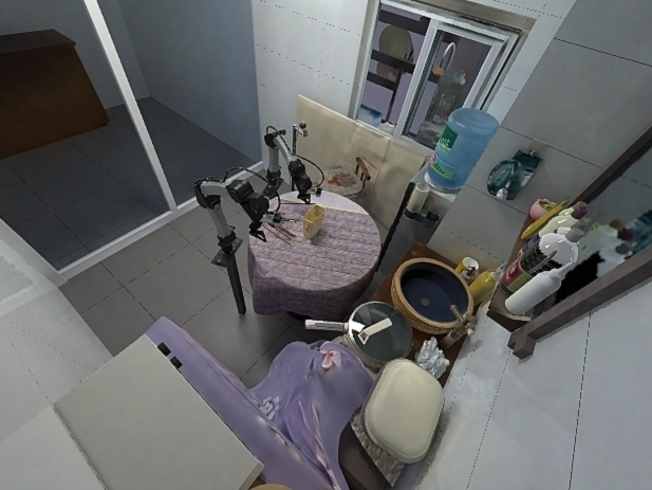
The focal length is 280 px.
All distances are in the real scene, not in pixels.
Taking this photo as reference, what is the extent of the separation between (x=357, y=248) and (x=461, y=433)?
105.2 centimetres

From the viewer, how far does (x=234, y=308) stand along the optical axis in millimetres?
2208

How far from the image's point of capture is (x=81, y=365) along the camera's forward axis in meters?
1.125

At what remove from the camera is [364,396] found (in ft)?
3.646

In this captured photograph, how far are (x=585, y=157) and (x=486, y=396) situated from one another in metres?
0.973

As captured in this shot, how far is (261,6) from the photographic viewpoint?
216.3cm

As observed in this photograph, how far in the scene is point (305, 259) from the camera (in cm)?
163.0

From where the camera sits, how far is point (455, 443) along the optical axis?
0.842m

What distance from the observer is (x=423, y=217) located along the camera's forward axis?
1814 mm

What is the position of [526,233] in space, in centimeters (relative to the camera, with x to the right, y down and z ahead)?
(76.9, -4.6, 108.6)

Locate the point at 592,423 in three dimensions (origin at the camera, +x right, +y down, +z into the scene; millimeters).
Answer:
(430, 288, 461)

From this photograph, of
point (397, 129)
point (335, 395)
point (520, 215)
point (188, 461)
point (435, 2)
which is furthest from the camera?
point (397, 129)

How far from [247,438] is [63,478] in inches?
19.08

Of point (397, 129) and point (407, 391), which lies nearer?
point (407, 391)

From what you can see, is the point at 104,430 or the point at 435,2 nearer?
the point at 104,430

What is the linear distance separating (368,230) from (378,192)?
0.717 meters

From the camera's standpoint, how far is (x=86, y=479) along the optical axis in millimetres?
557
